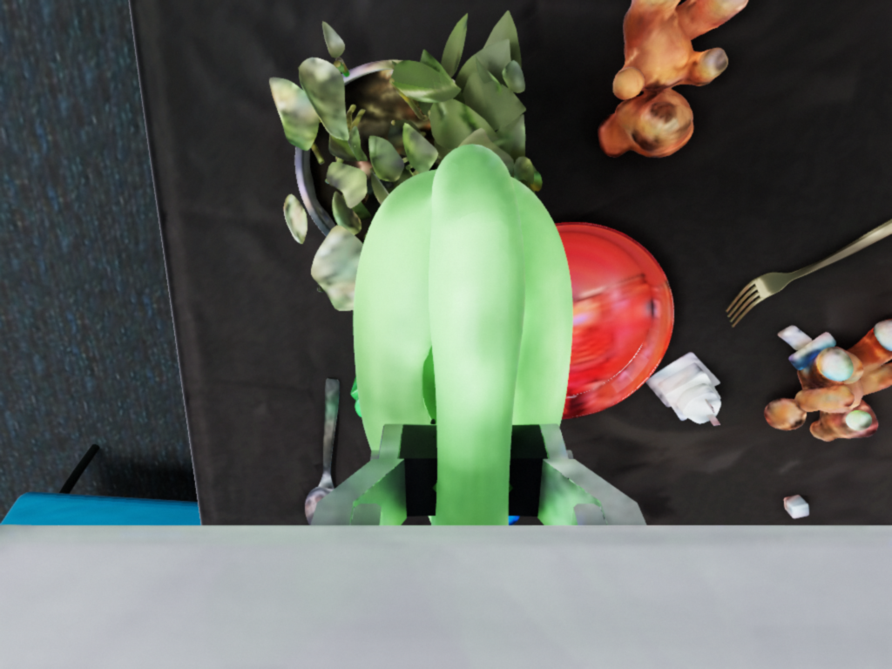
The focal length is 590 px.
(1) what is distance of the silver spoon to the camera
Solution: Depth: 23.6 in.
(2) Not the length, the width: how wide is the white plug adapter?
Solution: The white plug adapter: about 2.9 in.
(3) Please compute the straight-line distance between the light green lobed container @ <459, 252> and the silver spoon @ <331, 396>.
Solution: It's about 19.9 in.
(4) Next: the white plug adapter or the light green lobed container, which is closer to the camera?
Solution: It's the light green lobed container.
